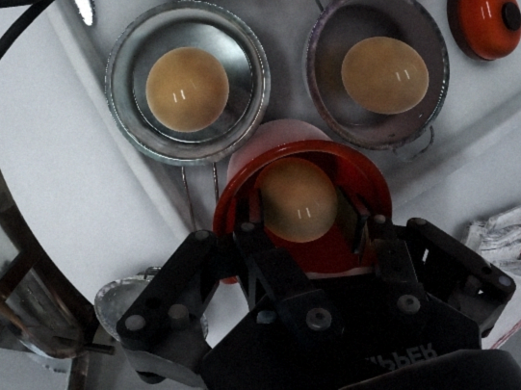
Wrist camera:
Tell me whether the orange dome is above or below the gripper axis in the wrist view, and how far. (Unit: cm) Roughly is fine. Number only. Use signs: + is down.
-13
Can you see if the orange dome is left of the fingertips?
nope
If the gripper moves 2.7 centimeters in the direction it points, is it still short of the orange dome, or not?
nope
